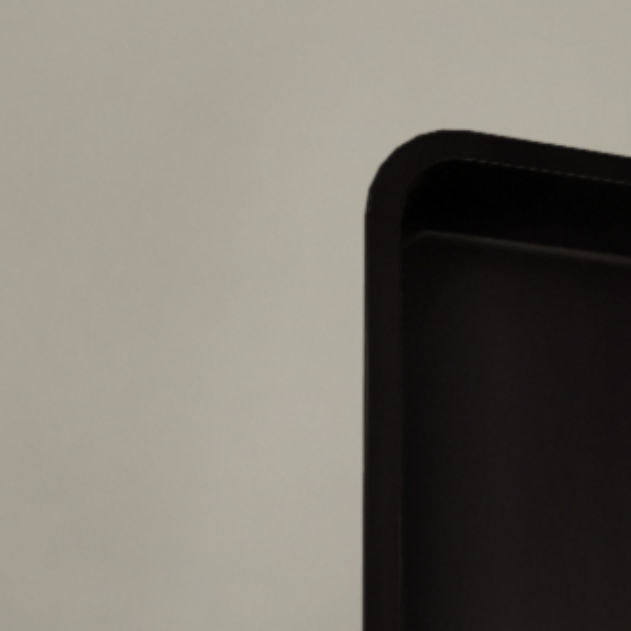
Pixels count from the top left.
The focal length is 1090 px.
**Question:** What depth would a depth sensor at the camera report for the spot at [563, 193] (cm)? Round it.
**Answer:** 23 centimeters

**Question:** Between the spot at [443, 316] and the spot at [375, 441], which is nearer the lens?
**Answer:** The spot at [375, 441]

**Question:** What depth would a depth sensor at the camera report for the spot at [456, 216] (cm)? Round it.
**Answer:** 24 centimeters

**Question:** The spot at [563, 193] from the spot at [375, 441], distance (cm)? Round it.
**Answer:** 7 centimeters

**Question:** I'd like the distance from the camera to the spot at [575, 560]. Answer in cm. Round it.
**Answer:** 23 centimeters

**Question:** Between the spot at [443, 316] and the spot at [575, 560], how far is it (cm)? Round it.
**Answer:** 6 centimeters

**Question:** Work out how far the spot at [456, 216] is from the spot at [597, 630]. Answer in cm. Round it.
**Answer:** 9 centimeters

